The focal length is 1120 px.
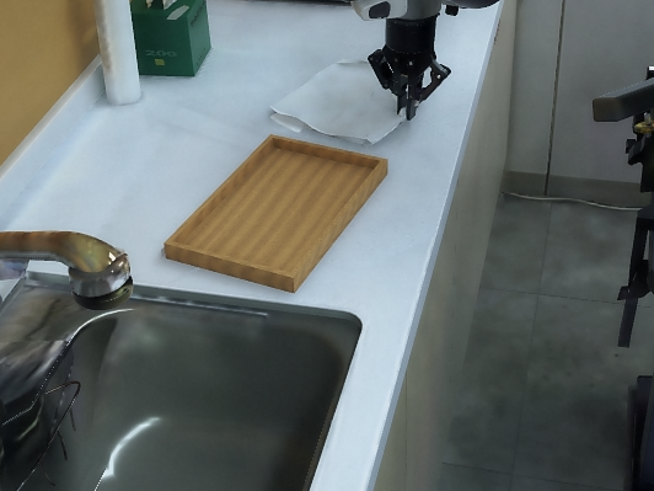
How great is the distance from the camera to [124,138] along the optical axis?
5.667 ft

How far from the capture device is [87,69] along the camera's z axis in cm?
181.6

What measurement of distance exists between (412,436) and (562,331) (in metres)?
1.13

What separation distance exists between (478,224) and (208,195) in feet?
2.88

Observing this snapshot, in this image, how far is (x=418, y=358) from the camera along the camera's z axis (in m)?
1.55

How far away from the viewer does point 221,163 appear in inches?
65.27

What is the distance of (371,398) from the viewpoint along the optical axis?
1.25 metres

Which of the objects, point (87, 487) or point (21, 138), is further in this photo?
point (21, 138)

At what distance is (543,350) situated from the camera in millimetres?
2573

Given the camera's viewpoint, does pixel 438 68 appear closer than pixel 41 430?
No

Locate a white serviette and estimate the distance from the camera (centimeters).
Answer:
(352, 116), 173.5 centimeters

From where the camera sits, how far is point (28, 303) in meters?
1.43

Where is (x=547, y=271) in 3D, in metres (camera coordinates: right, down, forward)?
(0.552, 0.064, 2.809)

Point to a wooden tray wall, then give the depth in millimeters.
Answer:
(224, 261), 1424 millimeters

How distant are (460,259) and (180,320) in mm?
727

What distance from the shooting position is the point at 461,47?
1935 millimetres

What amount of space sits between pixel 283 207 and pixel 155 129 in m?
0.32

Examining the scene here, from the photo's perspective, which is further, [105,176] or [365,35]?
[365,35]

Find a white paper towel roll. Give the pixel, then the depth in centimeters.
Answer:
[118,85], 179.2 centimeters

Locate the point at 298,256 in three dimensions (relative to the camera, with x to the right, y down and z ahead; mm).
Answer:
(-37, 14, 1450)
